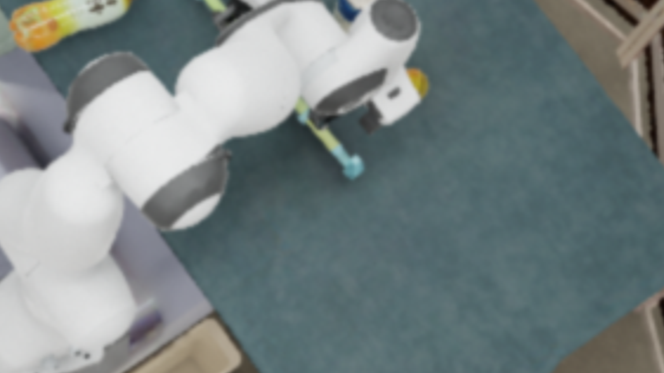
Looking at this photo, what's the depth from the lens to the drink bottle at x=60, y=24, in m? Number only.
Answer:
2.61
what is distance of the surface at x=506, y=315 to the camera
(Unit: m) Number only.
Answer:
2.64
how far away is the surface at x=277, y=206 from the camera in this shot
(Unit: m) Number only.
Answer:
2.64
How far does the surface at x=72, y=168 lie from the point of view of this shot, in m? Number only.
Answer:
1.96
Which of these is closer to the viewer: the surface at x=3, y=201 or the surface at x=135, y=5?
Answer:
surface at x=3, y=201
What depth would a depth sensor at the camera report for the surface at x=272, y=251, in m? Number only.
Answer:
2.62
